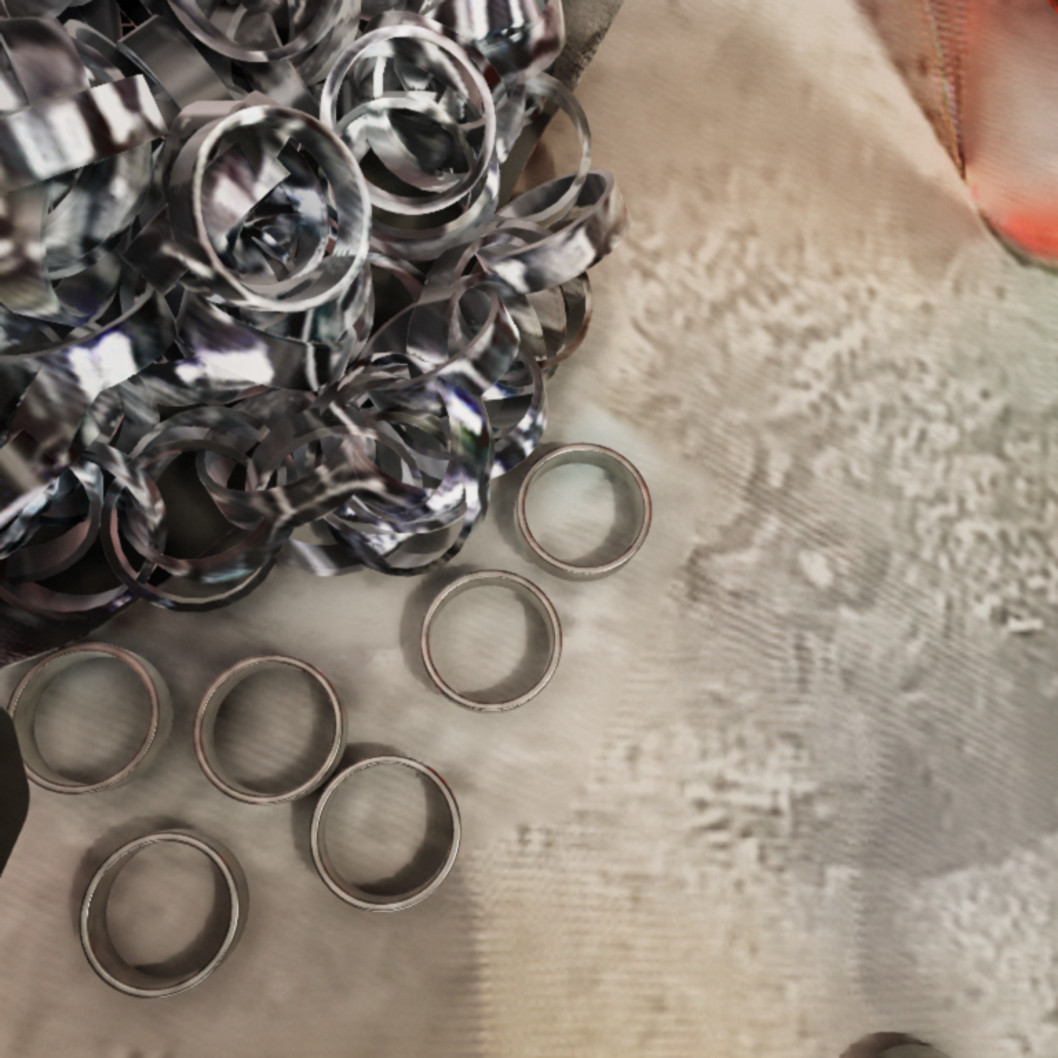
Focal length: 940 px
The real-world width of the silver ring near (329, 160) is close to two inches.
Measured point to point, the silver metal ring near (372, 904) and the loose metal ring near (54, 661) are four inches apart.
